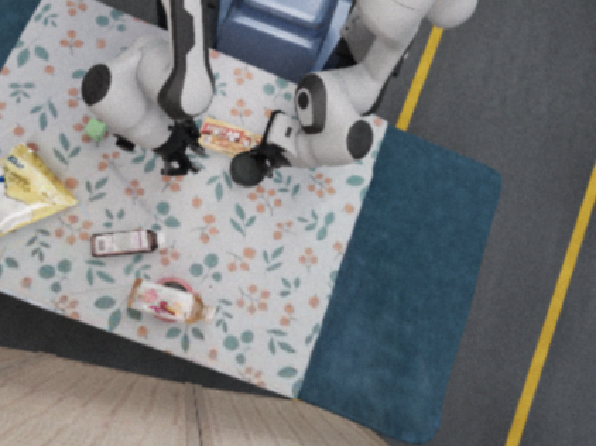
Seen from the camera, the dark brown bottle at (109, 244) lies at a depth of 1.24 m.
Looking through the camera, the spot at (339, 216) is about 1.40 m away.
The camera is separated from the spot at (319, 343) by 1.35 m.
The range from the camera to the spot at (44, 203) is 1.23 m.
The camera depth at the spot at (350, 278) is 1.39 m.
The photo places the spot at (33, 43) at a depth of 1.31 m.
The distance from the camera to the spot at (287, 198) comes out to 1.38 m.
